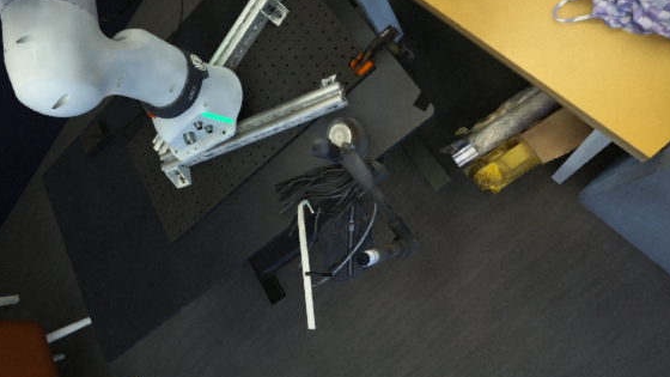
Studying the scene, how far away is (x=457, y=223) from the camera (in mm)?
1375

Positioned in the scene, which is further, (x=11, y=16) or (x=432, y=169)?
(x=432, y=169)

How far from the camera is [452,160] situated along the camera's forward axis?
1.402 meters

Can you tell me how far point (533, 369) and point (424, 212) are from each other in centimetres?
59.2

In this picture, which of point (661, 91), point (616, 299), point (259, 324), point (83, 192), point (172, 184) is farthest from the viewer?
point (259, 324)

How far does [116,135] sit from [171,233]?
347mm

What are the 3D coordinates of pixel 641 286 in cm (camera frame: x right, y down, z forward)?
(88.6, 28.4, 116.6)

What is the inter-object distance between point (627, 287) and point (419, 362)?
2.214 feet

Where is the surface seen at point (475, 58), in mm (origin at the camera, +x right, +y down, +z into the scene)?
(499, -466, 1409)

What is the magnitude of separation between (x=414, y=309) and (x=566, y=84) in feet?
3.206

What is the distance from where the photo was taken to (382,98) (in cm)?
74.5

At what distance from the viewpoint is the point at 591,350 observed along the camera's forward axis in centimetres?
119.5

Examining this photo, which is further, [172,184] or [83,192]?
[83,192]

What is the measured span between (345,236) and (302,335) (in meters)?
0.982

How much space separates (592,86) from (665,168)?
0.515ft

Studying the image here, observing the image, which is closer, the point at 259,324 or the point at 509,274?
the point at 509,274

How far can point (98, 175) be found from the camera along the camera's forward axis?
40.82 inches

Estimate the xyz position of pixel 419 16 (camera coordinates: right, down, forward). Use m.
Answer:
(0.320, -0.661, 1.504)

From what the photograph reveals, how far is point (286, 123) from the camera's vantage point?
2.546 feet

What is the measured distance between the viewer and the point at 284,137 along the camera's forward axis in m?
0.806

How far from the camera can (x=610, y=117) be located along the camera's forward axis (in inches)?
23.80

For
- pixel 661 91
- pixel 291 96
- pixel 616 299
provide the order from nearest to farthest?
pixel 661 91, pixel 291 96, pixel 616 299

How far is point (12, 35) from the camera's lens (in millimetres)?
445
